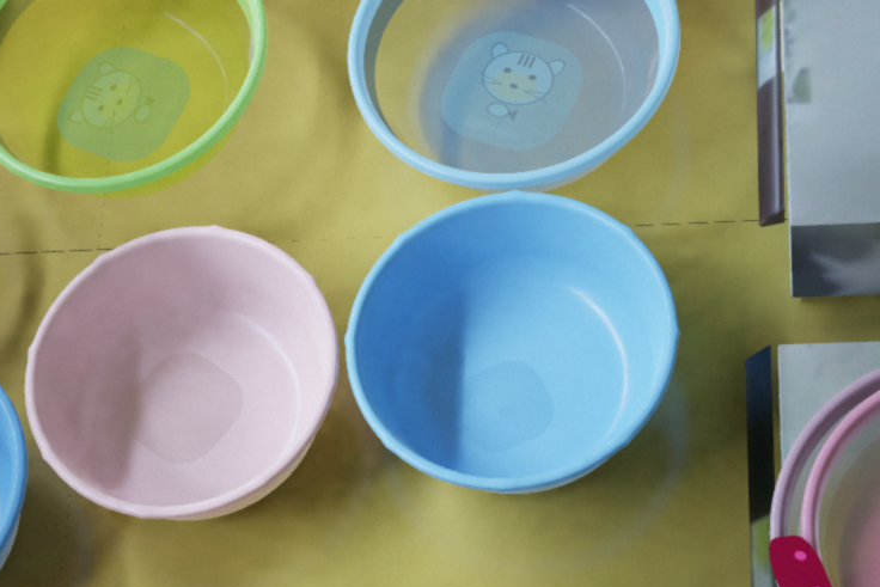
What is the width of the light blue basin at (x=576, y=332)?
Options: 0.35 metres | 0.64 metres
0.35 metres
depth from camera for the light blue basin at (x=576, y=332)
Options: 1.42 metres | 2.47 metres
2.47 metres
